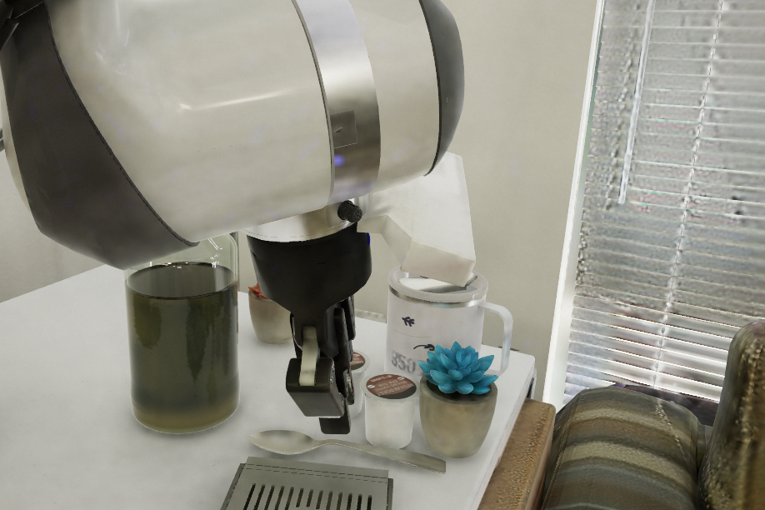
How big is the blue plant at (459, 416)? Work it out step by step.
Physical size ≈ 8.9 cm
Opposite edges: (456, 341), (461, 458)
Apparent size = √((461 − 456)² + (458 − 341)²) = 117 px
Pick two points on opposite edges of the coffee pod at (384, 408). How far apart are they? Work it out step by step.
Physical size ≈ 4.0 cm
Opposite edges: (365, 406), (414, 413)
Apparent size = √((414 − 365)² + (413 − 406)²) = 49 px
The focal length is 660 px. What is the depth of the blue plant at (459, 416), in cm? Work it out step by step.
Depth = focal length × physical size / apparent size = 660 × 8.9 / 117 = 50.2 cm
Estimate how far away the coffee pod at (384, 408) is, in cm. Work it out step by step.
Depth = focal length × physical size / apparent size = 660 × 4.0 / 49 = 53.9 cm
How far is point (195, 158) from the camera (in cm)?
22.7
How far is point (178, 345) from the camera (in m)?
0.510
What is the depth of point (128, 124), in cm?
21.6
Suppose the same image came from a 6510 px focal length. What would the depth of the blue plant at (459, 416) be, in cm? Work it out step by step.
Depth = focal length × physical size / apparent size = 6510 × 8.9 / 117 = 495.2 cm
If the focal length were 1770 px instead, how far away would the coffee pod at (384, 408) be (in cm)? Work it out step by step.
Depth = focal length × physical size / apparent size = 1770 × 4.0 / 49 = 144.5 cm
